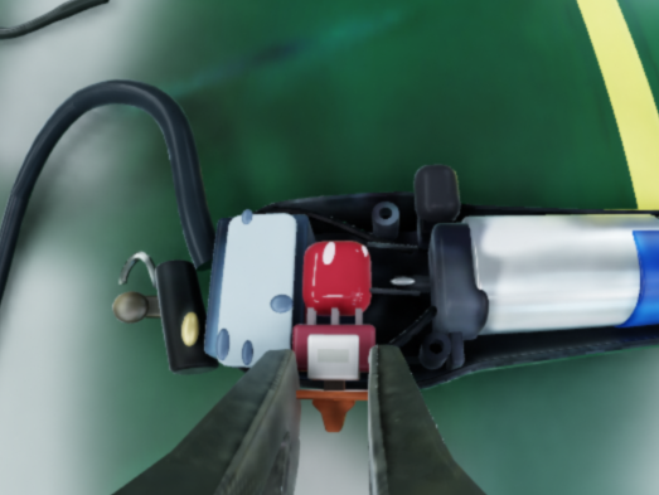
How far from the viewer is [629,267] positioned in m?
0.090

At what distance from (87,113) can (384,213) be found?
0.122m

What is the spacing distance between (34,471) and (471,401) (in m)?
0.146

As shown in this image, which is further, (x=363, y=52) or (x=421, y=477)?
(x=363, y=52)

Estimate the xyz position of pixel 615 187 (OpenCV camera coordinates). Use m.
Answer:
(0.092, -0.020, 0.137)

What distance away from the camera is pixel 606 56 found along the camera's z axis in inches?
5.81

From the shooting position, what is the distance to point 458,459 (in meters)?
0.124

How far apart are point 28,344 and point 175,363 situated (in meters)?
0.083

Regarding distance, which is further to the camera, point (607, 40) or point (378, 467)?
point (607, 40)

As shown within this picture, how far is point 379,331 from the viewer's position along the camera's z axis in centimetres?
10.9

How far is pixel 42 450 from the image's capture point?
135 mm

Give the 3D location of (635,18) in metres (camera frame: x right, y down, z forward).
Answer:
(0.120, -0.093, 0.151)

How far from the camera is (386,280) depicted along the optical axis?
11.4 centimetres

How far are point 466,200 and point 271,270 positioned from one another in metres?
0.070

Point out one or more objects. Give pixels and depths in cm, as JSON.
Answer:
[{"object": "black electric screwdriver", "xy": [480, 263], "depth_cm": 9.4}]

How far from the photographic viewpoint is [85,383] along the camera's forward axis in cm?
13.8

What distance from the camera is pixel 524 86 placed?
0.147m

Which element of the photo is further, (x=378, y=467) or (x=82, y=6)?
(x=82, y=6)
